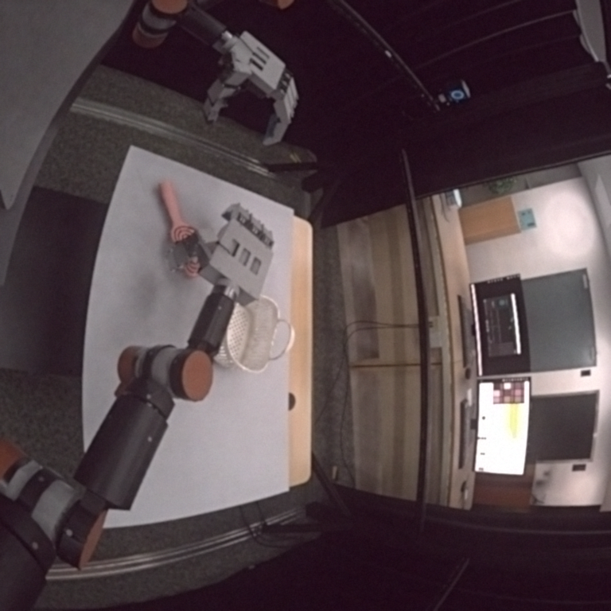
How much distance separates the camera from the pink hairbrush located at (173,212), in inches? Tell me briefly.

That's 22.6 inches.

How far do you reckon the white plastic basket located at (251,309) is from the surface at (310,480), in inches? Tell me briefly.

approx 53.9 inches

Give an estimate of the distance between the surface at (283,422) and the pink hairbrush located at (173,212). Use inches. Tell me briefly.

~22.5 inches

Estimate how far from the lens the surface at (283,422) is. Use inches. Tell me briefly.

Maybe 29.1 inches.

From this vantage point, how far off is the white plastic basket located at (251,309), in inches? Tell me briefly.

The depth is 27.7 inches.

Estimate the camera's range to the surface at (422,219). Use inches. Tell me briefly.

About 67.6 inches from the camera.

